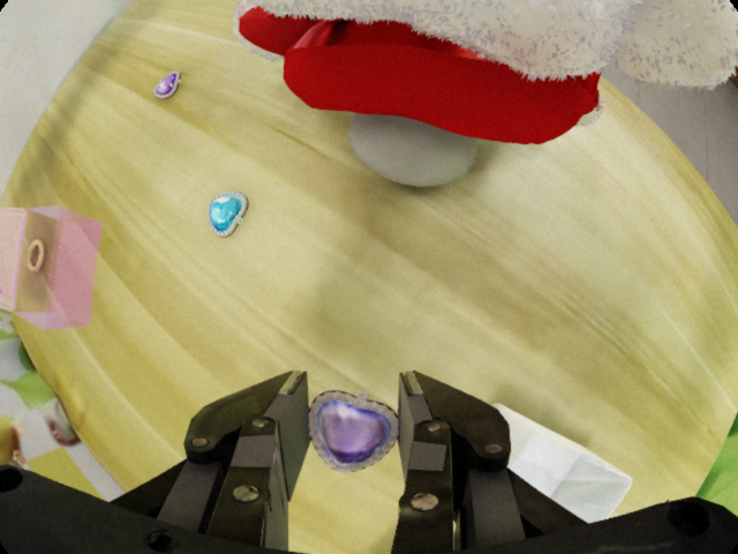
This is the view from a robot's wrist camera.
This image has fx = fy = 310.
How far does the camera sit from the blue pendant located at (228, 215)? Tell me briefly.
0.193 meters from the camera.
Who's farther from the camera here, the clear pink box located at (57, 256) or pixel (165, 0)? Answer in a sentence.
Pixel (165, 0), it's more distant.
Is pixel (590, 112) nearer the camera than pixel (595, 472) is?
yes
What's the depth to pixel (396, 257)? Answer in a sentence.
Its depth is about 0.192 meters.
